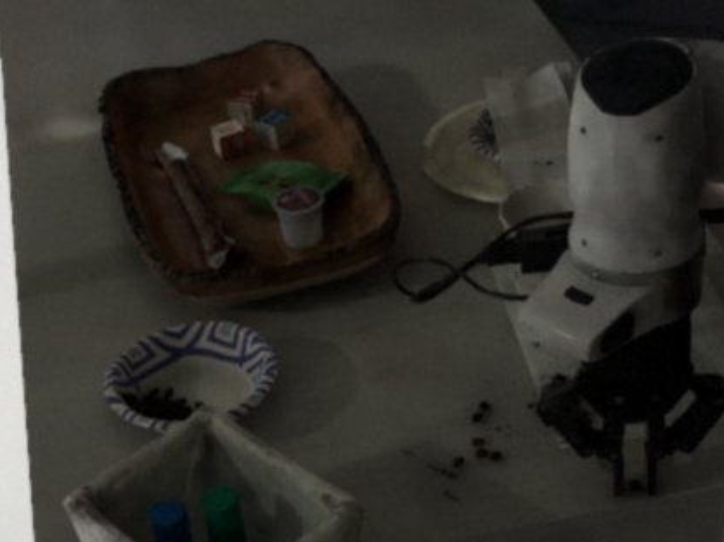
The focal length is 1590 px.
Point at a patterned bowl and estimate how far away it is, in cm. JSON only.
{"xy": [167, 355], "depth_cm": 142.5}
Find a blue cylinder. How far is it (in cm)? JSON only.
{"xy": [174, 537], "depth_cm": 117.9}
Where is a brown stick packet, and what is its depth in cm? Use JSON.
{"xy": [196, 194], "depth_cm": 161.1}
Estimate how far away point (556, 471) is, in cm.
124.8
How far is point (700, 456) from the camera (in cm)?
123.4
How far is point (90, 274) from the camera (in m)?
1.59
